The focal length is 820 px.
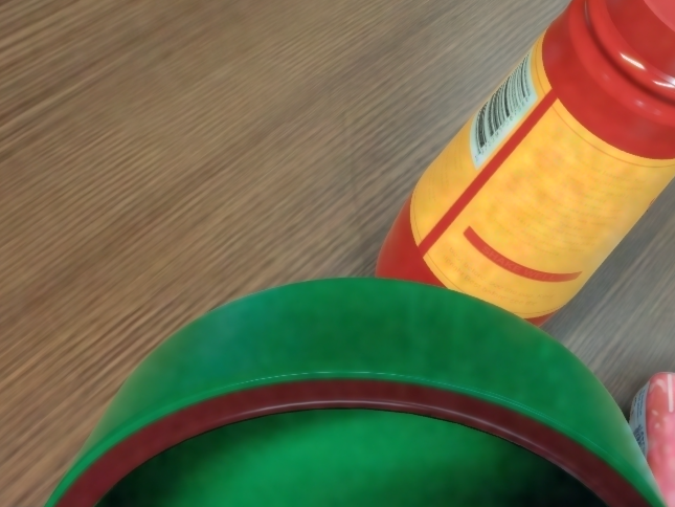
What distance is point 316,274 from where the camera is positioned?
11.42 inches

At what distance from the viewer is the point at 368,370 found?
6.6 centimetres

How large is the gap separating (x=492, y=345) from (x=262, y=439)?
0.031 meters

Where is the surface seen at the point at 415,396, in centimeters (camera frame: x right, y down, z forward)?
(0.6, 1.2, 6.6)

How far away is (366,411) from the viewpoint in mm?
88

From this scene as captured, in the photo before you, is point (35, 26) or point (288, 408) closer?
point (288, 408)

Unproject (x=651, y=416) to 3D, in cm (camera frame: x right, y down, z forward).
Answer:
(10.6, 5.5, 27.2)

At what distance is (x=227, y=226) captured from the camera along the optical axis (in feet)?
0.952

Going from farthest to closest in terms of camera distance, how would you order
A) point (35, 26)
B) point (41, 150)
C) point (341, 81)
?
point (341, 81) > point (35, 26) > point (41, 150)

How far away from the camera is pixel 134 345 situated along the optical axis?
259 mm

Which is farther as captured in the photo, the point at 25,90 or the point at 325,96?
the point at 325,96

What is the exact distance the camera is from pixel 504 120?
206 mm

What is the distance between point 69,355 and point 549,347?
20.1 cm

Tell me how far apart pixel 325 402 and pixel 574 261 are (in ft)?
0.546

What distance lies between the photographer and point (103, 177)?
28.6 centimetres

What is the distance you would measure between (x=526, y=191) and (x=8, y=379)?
0.519 ft

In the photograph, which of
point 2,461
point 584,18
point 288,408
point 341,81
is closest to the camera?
point 288,408

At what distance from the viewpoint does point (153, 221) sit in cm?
28.3

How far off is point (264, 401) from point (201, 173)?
9.37 inches

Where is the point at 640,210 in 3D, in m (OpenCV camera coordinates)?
(0.078, -0.011, 0.209)

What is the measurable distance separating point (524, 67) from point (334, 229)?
116 mm

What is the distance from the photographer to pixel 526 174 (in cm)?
20.3
